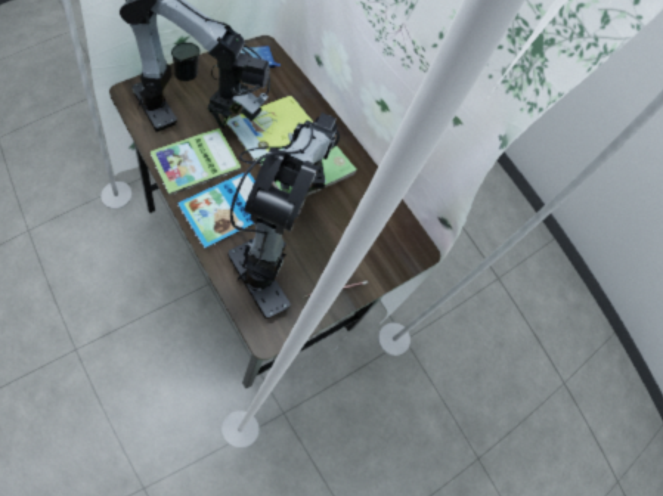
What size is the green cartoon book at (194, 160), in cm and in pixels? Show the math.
Actual span: about 21.4 cm
Edges: (159, 173), (230, 148)
Apparent span = sqrt((230 - 159)^2 + (173 - 148)^2) = 75 px
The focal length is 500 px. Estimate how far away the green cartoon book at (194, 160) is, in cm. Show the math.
Distance = focal length * actual span / apparent span = 500 * 21.4 / 75 = 142.7 cm
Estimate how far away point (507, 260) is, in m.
2.241
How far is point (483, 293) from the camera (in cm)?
215.6
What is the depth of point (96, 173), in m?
2.161
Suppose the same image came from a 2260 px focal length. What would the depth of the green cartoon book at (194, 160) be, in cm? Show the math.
Distance = focal length * actual span / apparent span = 2260 * 21.4 / 75 = 644.9 cm
